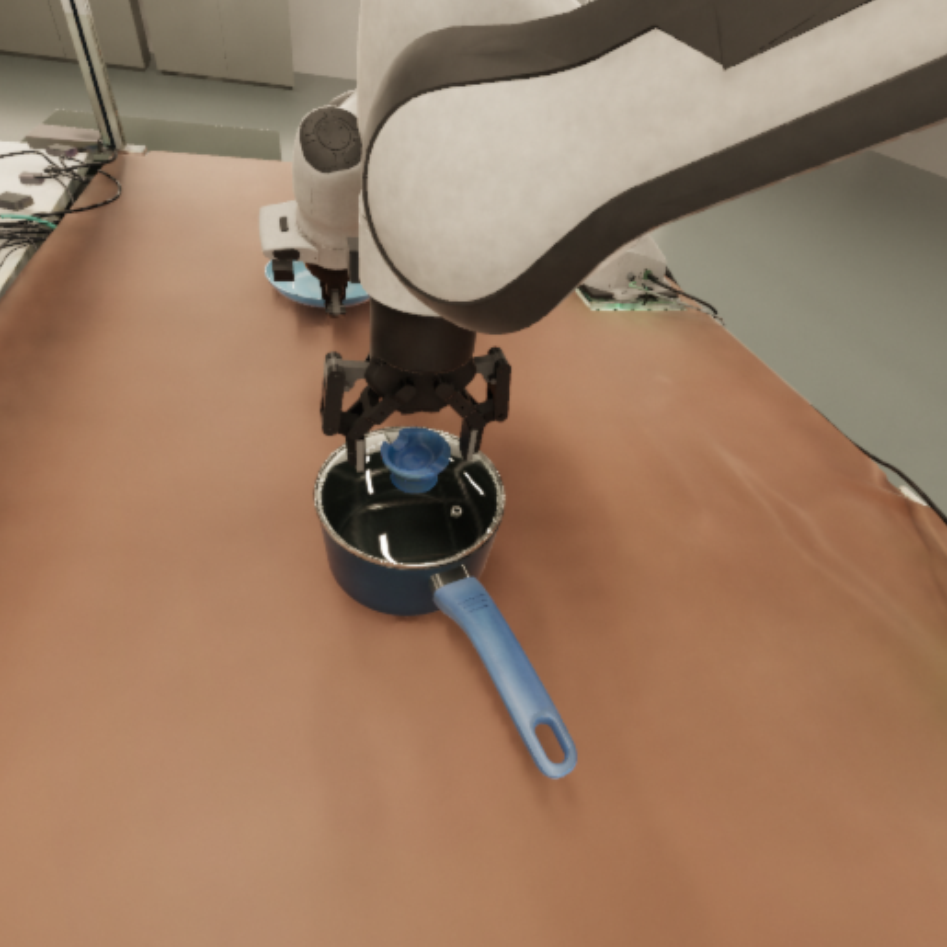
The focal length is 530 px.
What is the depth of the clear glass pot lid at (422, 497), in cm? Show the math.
Real span ≈ 17.2 cm
Edge pixels: (313, 497), (505, 497)
Span in pixels = 505 − 313 = 192 px
Depth = focal length × real span / span in pixels = 530 × 17.2 / 192 = 47.5 cm
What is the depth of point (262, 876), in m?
0.340
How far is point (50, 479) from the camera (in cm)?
53.9
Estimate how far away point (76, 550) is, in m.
0.485
